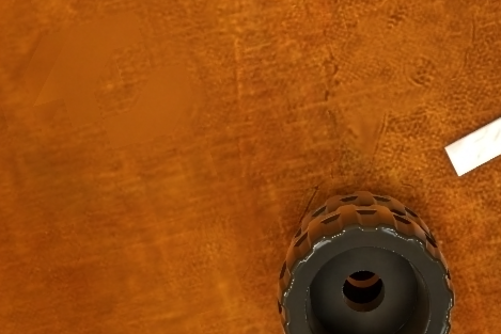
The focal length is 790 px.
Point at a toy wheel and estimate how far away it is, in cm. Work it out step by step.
Position in the image: (335, 323)
Endpoints: (278, 312), (449, 275)
Apparent size = sqrt((449 - 278)^2 + (312 - 275)^2) = 175 px
Real size ≈ 5.8 cm
Distance = focal length * real size / apparent size = 790 * 5.8 / 175 = 26.2 cm
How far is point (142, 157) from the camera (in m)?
0.316
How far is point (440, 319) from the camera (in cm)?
26.1
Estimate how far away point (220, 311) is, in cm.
32.6
